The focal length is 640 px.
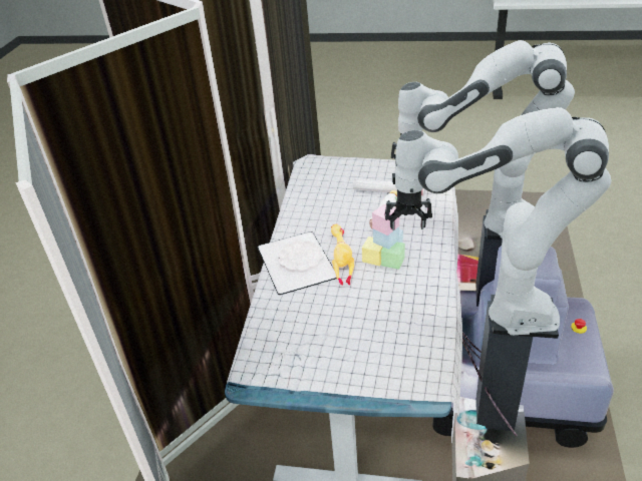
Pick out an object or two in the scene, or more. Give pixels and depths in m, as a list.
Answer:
- green cube (395, 262): 2.330 m
- white paint palette (294, 254): 2.445 m
- blue cube (392, 238): 2.325 m
- orange rubber chicken (340, 253): 2.346 m
- white board (324, 273): 2.352 m
- yellow cube (369, 248): 2.344 m

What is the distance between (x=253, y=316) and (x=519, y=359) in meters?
0.916

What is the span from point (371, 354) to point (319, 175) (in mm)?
1084

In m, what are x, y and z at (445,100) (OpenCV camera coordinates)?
(0.421, -0.472, 2.142)

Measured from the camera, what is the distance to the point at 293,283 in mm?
2322

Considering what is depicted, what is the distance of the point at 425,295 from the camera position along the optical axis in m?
2.230

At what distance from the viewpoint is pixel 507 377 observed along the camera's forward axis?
2.208 m

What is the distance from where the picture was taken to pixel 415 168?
1855 mm

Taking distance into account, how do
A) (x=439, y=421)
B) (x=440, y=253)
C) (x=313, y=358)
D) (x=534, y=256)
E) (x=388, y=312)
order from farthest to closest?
(x=439, y=421)
(x=440, y=253)
(x=388, y=312)
(x=313, y=358)
(x=534, y=256)

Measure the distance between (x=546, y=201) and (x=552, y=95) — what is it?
48.5cm

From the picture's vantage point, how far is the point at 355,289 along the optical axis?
2277 millimetres

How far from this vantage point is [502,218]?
94.57 inches

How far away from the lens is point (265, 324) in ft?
7.130

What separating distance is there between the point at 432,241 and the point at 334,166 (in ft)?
2.273

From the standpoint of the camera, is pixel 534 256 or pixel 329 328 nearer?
pixel 534 256

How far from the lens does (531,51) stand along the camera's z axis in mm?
2049

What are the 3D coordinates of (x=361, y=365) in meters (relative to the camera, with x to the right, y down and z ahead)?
(0.128, 0.393, 2.000)

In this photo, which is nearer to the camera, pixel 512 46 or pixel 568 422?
pixel 512 46
